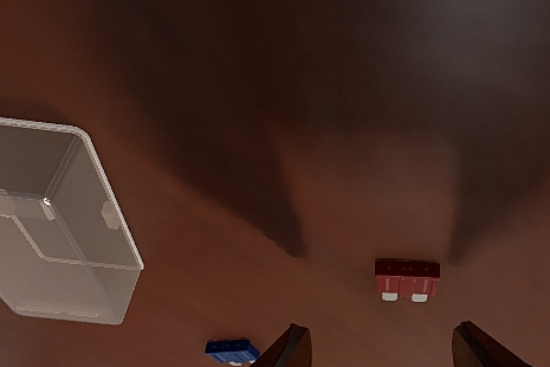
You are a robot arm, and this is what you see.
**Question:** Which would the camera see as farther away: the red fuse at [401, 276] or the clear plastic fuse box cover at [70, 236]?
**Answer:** red fuse

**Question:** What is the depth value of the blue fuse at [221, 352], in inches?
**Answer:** 8.4

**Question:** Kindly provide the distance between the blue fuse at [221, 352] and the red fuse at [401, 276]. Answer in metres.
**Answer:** 0.095

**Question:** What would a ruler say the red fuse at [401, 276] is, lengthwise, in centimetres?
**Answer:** 1.8

